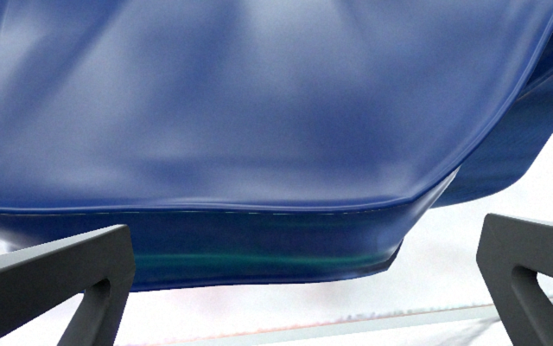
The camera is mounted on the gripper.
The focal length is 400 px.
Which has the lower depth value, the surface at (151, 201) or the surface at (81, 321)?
surface at (81, 321)
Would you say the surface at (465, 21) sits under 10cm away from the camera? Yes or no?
no
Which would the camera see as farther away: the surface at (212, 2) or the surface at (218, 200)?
surface at (212, 2)
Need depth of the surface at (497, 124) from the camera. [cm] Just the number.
19.1
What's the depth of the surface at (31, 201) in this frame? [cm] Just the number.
18.9
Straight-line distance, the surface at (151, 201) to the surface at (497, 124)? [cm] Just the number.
17.0
